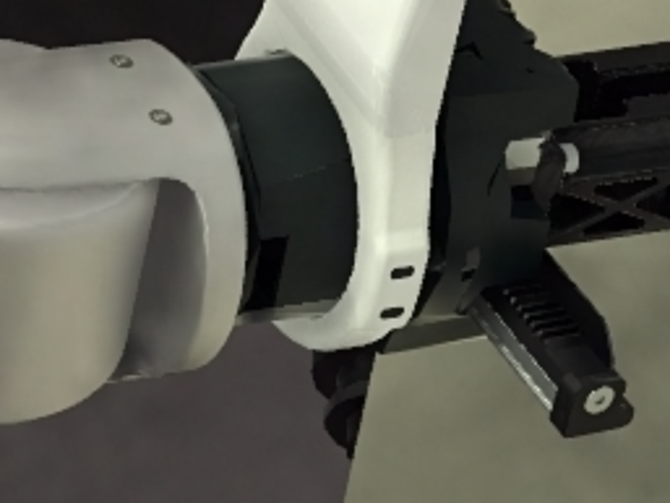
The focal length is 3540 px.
Prompt: please estimate depth for pixel (x=379, y=321)
Answer in millimetres. Digits only.
Response: 646

Prompt: Is pixel (x=136, y=100) at a shallower depth than pixel (x=637, y=327)? (Y/N)
Response: Y.

Prompt: Estimate depth: pixel (x=324, y=24). Answer in millimetres. Digits only.
Response: 635

